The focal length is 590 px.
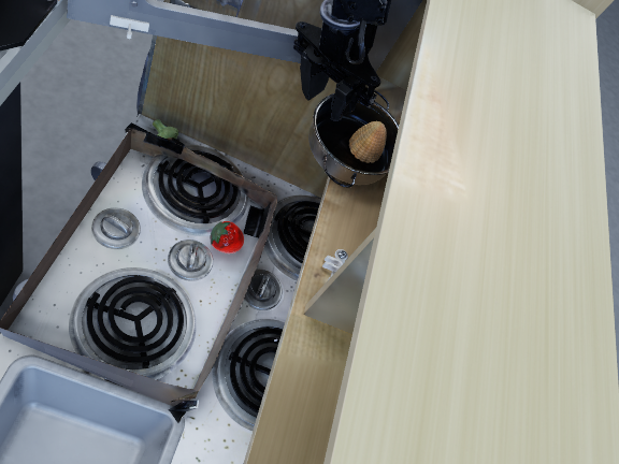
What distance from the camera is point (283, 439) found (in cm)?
43.5

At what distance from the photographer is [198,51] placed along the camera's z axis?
0.70 meters

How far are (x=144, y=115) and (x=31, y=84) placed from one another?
0.84m

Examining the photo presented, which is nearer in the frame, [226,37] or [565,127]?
[565,127]

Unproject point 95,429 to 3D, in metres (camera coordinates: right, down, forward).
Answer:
(-0.238, 0.220, 0.670)

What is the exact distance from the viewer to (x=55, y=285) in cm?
66.7

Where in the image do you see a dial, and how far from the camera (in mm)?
(118, 226), 709 mm

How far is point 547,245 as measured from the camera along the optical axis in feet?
1.21

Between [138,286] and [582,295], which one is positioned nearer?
[582,295]

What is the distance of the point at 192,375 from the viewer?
0.67 metres

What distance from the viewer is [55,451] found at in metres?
0.65

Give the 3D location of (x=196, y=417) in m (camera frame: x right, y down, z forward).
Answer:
(-0.123, 0.202, 0.651)

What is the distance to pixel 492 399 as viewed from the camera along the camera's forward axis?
30.0 centimetres

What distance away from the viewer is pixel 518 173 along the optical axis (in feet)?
1.29

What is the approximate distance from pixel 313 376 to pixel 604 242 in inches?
9.23

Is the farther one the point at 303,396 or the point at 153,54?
the point at 153,54

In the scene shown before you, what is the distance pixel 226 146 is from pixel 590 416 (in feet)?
2.02

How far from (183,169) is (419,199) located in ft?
1.61
